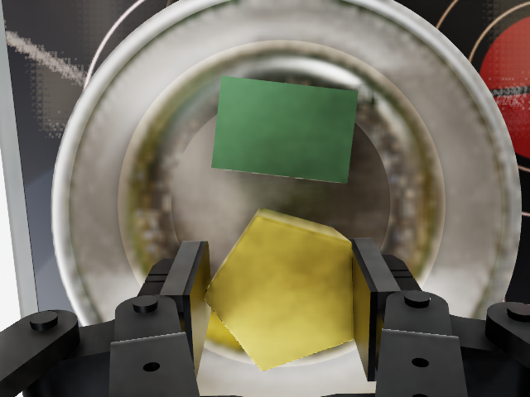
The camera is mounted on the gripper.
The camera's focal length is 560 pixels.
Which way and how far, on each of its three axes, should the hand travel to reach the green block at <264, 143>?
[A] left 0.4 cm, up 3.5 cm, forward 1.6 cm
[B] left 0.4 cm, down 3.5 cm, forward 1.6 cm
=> [A] left 0.4 cm, up 3.5 cm, forward 1.6 cm
